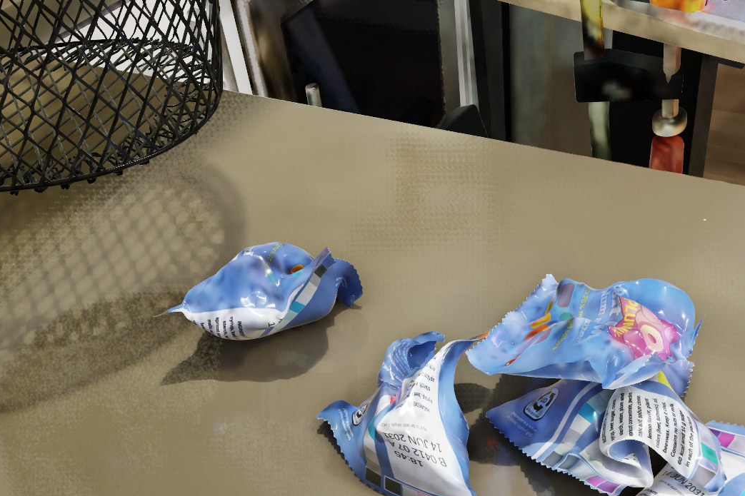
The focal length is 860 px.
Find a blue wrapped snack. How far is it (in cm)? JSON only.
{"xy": [620, 317], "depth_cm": 26.2}
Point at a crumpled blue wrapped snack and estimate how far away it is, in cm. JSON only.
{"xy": [413, 443], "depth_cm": 25.9}
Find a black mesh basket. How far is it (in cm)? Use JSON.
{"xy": [213, 74], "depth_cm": 32.9}
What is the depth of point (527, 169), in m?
0.412
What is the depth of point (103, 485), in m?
0.290
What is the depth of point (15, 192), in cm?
30.7
